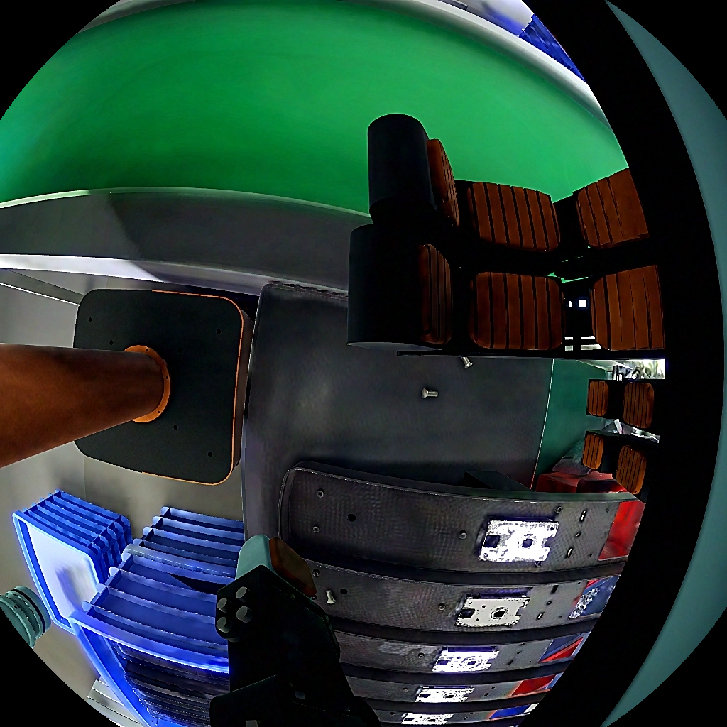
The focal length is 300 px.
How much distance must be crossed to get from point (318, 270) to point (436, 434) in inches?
5.89

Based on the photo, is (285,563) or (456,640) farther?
(456,640)

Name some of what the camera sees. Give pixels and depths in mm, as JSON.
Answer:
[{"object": "silver rectangular plate", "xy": [531, 528], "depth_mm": 166}, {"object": "dark grey panel", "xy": [394, 510], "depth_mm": 189}]

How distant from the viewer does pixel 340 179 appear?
0.720 feet

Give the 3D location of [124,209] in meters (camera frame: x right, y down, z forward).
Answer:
(-0.178, -0.115, 0.154)

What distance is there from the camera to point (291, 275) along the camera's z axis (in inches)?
7.13

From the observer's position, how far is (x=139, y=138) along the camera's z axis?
0.588 ft

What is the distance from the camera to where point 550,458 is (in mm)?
270

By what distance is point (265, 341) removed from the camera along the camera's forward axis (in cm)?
20.1

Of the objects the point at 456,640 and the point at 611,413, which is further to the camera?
the point at 456,640

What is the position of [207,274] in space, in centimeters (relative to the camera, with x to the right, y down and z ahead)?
(-12.1, -6.9, 20.5)

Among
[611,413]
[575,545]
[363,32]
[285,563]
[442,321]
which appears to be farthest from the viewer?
[363,32]

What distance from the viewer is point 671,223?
23mm

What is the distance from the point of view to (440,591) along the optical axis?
0.182 metres

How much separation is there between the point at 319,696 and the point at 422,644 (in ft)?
0.709

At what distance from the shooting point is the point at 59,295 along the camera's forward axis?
608mm

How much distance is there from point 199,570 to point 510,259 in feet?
2.995

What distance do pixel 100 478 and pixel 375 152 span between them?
53.45 inches
